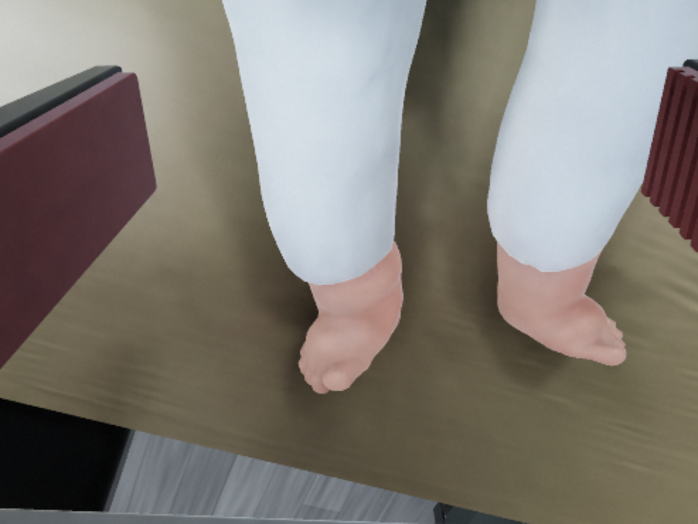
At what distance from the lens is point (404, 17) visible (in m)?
0.172

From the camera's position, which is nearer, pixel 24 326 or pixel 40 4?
pixel 24 326

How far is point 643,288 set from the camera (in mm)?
303

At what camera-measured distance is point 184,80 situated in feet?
0.797

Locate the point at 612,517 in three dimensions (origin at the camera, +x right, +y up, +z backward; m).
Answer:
(0.164, -0.159, -0.390)

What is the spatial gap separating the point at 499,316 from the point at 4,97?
0.235m

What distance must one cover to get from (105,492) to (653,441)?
323 mm

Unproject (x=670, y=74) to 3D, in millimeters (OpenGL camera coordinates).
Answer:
(50, 29, -99)

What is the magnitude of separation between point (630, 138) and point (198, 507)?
146.6 centimetres

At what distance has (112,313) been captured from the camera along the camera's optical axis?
0.296 metres

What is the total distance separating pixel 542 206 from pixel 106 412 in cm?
24.2

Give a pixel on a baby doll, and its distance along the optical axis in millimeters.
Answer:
(334, 115), 182 millimeters

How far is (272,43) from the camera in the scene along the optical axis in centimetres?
16.8

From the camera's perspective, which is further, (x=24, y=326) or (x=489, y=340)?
(x=489, y=340)

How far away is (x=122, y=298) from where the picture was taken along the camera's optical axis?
0.292 metres

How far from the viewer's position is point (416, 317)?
306 mm

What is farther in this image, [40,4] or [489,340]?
[489,340]

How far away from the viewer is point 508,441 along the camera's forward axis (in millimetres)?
352
